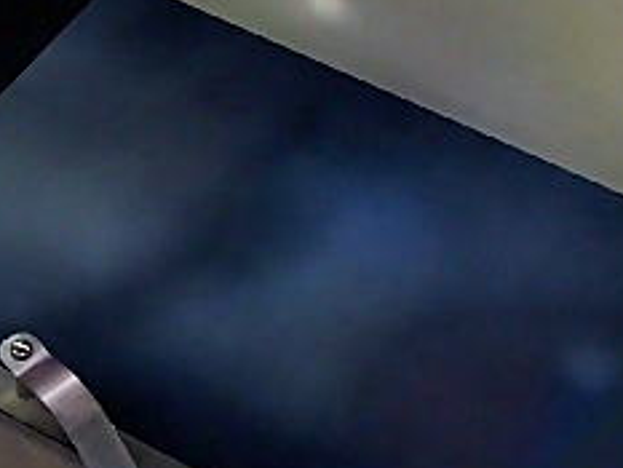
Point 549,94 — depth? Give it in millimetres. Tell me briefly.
282 mm from the camera.
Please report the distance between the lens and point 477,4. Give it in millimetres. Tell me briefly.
276 mm.
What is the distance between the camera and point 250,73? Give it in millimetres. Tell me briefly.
Roughly 792 mm.
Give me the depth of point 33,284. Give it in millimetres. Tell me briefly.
705 mm from the camera.
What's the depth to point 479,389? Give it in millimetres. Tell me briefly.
It's about 686 mm away.
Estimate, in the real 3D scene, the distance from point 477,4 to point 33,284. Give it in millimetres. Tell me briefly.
That's roughly 456 mm.
